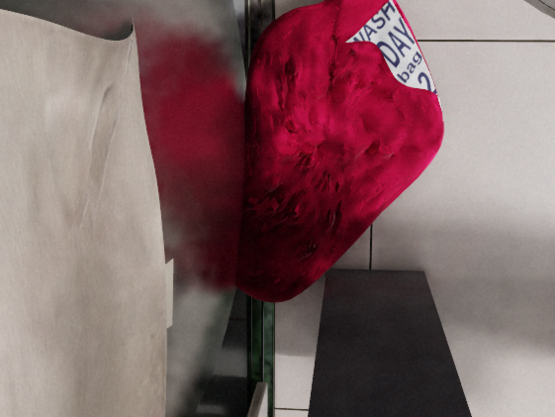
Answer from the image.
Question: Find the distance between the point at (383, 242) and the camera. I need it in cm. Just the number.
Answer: 109.9

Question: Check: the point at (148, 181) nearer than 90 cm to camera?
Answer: yes

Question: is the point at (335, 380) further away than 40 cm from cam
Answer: yes

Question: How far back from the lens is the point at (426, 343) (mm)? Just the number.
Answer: 822

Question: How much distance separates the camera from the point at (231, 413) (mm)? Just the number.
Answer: 1174

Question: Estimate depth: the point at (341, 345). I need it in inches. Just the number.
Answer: 32.1

